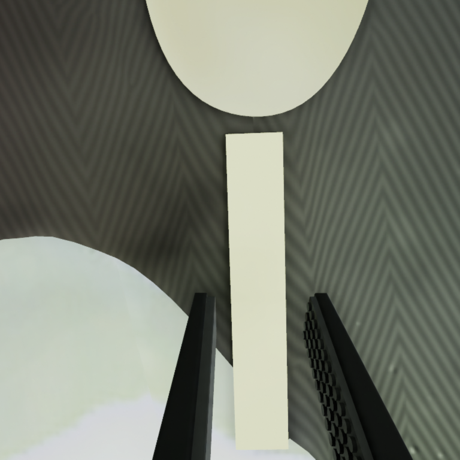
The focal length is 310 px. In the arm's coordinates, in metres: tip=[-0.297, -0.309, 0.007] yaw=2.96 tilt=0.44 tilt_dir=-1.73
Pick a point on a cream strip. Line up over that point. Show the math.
Cream strip: at (251, 263)
Spot straight below the gripper: (255, 297)
Offset right in the picture ≈ -0.002 m
Offset up in the picture ≈ 0.016 m
Picture right, in the arm's axes = (cos(yaw), sin(yaw)) = (cos(2.96), sin(2.96)) = (-0.984, 0.181)
Picture up, in the arm's axes = (-sin(yaw), cos(yaw)) = (-0.181, -0.984)
Move = offset right × picture right + offset up × picture up = -0.002 × (-0.984, 0.181) + 0.016 × (-0.181, -0.984) = (-0.001, -0.016) m
New position = tip + move = (-0.297, -0.309) + (-0.001, -0.016) = (-0.298, -0.325) m
Length of the move = √((-0.001)² + (-0.016)²) = 0.016 m
Lined up before the move (within 0.02 m)? 0.016 < 0.02, so yes
